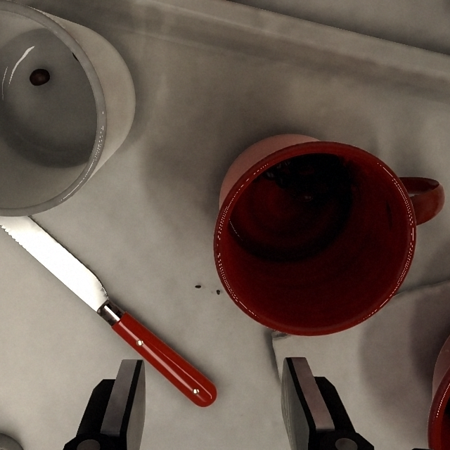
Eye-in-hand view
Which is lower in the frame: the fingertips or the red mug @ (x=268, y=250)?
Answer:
The fingertips
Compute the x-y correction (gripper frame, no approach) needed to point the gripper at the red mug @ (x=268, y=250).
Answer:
Right: 3.8 cm, down: 1.0 cm
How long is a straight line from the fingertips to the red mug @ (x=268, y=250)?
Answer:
15.4 cm
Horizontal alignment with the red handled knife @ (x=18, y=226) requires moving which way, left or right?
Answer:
Left
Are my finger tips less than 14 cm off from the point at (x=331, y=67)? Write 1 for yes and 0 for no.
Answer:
0
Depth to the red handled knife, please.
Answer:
30.0 cm
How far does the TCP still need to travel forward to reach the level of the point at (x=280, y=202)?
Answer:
14.8 cm
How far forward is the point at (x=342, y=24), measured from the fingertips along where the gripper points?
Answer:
15.4 cm
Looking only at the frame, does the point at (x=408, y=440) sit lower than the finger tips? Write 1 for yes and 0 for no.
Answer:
1
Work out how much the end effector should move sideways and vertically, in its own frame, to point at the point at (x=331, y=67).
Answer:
Right: 6.8 cm, up: 9.8 cm
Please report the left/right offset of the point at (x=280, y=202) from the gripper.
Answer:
Right: 4.5 cm
